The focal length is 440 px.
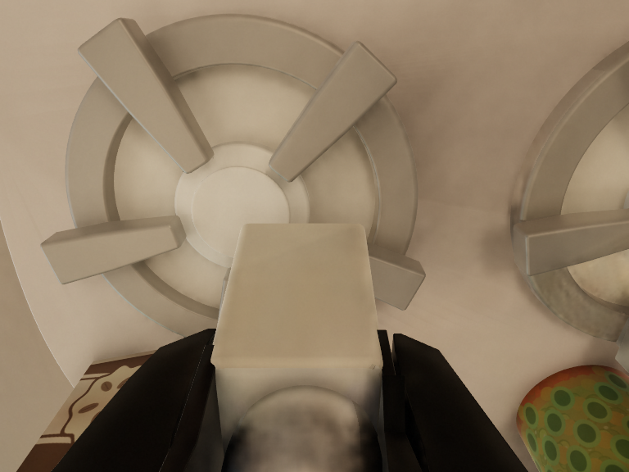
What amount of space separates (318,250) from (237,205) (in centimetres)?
6.0

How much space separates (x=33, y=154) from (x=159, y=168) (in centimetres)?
4.8

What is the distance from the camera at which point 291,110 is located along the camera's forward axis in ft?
0.513

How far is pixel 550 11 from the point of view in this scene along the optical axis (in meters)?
0.145

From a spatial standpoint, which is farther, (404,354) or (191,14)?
(191,14)

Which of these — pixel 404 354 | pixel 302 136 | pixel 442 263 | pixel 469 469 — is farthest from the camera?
pixel 442 263

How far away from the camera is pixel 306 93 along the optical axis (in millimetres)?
154

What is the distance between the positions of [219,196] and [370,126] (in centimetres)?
5.9

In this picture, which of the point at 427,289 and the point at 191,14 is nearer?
the point at 191,14

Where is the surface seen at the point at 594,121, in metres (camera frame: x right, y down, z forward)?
(0.096, -0.039, 0.151)

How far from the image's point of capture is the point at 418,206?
0.173 meters

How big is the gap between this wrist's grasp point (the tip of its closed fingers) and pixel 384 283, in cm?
7.9

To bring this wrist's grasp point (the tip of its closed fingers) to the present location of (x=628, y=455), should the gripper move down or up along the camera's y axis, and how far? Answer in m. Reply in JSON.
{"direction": "down", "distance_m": 0.053}

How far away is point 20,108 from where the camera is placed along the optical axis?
158mm

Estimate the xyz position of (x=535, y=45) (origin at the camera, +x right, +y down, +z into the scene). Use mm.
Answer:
(75, -65, 149)

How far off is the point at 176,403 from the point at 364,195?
0.389ft

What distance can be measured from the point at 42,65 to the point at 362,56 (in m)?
0.111

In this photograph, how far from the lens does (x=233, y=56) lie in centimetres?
14.3

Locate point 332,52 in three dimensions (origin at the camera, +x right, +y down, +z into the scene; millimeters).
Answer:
(6, -59, 142)

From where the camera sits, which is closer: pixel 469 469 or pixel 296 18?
pixel 469 469

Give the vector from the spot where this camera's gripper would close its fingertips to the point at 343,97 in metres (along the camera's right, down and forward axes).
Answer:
(0.012, -0.071, 0.046)

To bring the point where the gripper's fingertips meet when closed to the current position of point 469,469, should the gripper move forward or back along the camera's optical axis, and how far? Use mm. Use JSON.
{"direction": "back", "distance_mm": 32}

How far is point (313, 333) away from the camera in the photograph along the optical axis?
7.8 cm

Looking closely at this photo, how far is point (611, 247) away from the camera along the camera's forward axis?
6.10 inches

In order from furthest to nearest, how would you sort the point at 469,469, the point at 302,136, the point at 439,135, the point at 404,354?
the point at 439,135 > the point at 302,136 > the point at 404,354 > the point at 469,469

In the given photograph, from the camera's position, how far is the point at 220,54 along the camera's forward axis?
142 millimetres

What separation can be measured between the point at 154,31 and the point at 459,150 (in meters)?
0.113
